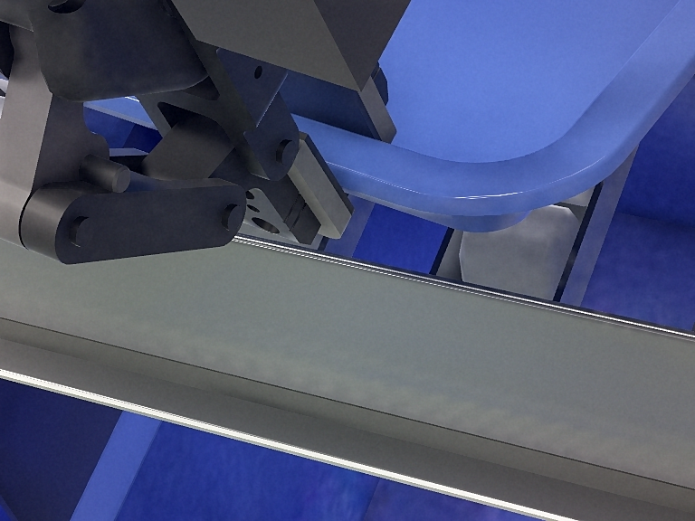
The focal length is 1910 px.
> Say the depth of point x=33, y=267. Measure in centimetres. Return JSON.
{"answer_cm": 49.6}
> Do you think point x=636, y=268 or point x=508, y=240 is closer to the camera? Return JSON.
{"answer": "point x=508, y=240"}
> What distance separates point x=480, y=19 from the camera (centimetres)? Return JSON.
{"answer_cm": 48.3}
> does point x=589, y=127 sit further than 20 cm away from the lens
Return JSON.
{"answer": true}
> What's the depth to point x=668, y=455 (centimetres)? Return JSON.
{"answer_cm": 45.1}
> From this vantage point, how far off is point x=371, y=327 (centimetres)? Return JSON.
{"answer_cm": 45.2}
